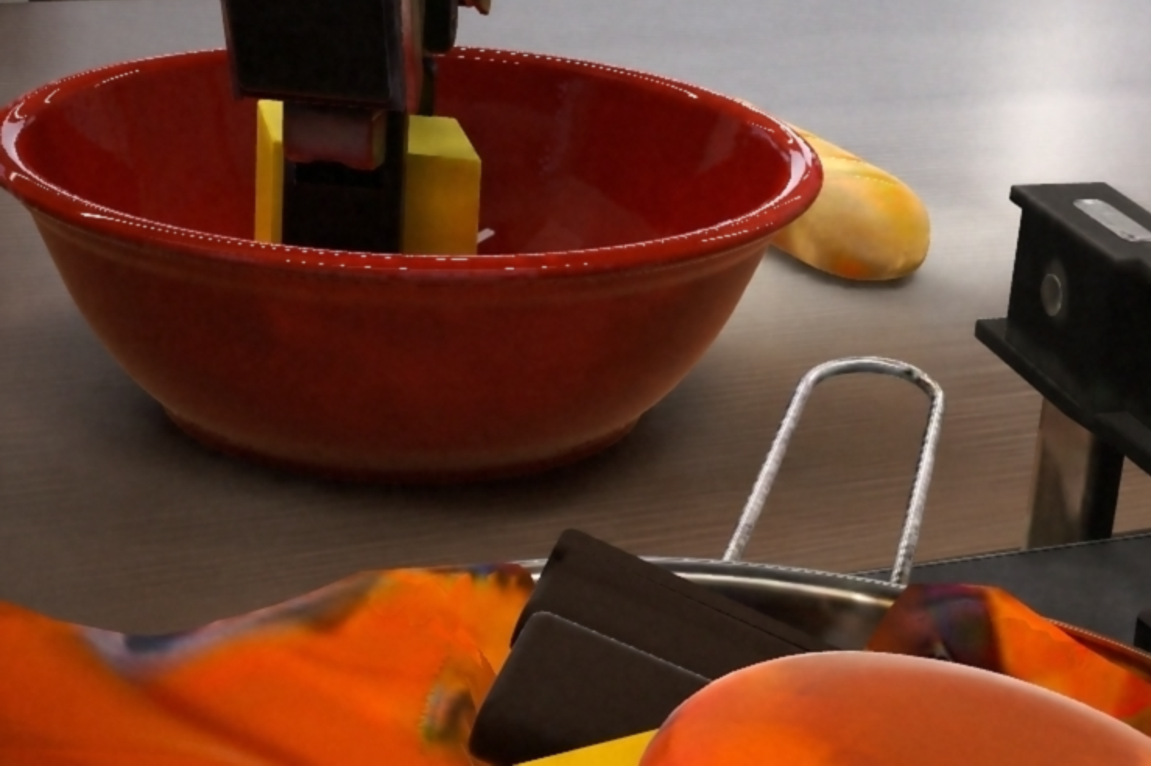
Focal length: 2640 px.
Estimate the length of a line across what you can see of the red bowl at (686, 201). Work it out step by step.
Physical span ≈ 12.6 cm
Edges: (56, 264), (758, 264)
Span in pixels = 758 - 56 = 702 px
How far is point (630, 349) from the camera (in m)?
0.472
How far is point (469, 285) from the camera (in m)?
0.440
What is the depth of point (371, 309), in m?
0.445
